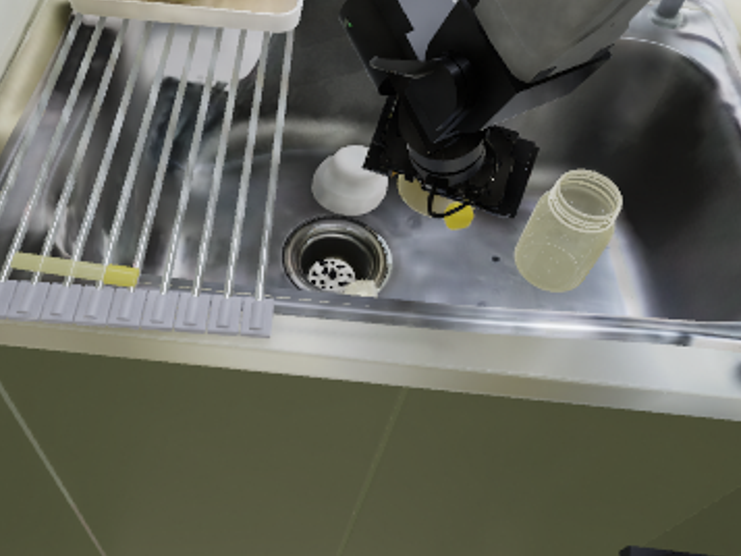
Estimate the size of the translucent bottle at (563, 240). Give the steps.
Real span: about 12.1 cm
Endpoints: (540, 287), (597, 174)
Span in pixels = sqrt((597 - 540)^2 + (287 - 174)^2) = 127 px
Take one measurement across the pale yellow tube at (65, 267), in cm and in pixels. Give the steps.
Real span: about 7.8 cm
Endpoints: (12, 260), (136, 278)
Span in pixels = sqrt((136 - 12)^2 + (278 - 260)^2) = 125 px
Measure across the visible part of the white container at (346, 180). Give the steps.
Real span: about 7.0 cm
Endpoints: (330, 155), (367, 212)
Span in pixels = sqrt((367 - 330)^2 + (212 - 155)^2) = 68 px
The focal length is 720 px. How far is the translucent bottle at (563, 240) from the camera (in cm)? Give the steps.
Distance from the camera = focal length * real span / span in pixels = 720 * 12.1 / 127 = 68.6 cm
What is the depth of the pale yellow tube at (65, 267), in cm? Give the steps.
Distance from the camera = focal length * real span / span in pixels = 720 * 7.8 / 125 = 44.9 cm
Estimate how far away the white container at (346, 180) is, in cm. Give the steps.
Distance from the camera = focal length * real span / span in pixels = 720 * 7.0 / 68 = 74.1 cm
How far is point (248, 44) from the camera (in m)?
0.71
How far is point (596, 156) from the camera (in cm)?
75.9
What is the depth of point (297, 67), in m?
0.75
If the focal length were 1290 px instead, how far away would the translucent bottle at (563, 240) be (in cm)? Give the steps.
Distance from the camera = focal length * real span / span in pixels = 1290 * 12.1 / 127 = 122.9 cm
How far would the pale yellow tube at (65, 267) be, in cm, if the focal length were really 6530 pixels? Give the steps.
Distance from the camera = focal length * real span / span in pixels = 6530 * 7.8 / 125 = 407.5 cm
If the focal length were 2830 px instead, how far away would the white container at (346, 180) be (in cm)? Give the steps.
Distance from the camera = focal length * real span / span in pixels = 2830 * 7.0 / 68 = 291.3 cm
